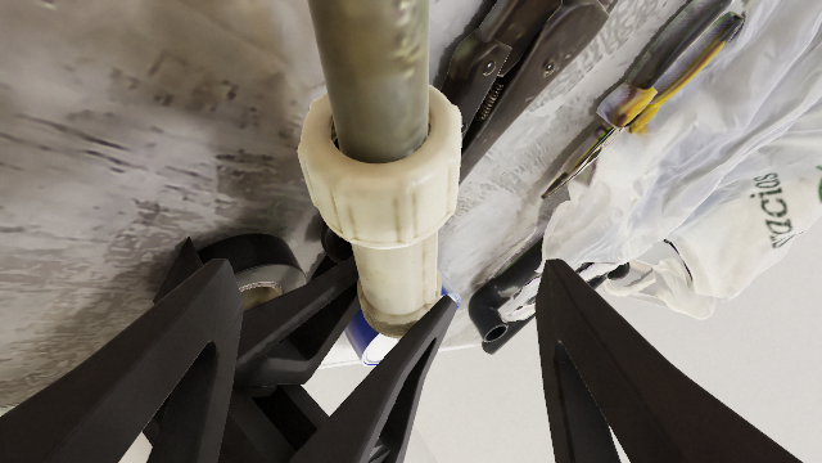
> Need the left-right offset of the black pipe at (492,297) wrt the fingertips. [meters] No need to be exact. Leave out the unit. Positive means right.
0.08
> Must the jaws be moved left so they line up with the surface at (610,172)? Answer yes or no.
No.
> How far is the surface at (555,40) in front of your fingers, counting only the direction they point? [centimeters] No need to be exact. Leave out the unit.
14
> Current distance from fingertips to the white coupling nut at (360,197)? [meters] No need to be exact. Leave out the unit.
0.02
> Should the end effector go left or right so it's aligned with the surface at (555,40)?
right
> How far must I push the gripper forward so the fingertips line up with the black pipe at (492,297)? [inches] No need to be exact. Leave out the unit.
9
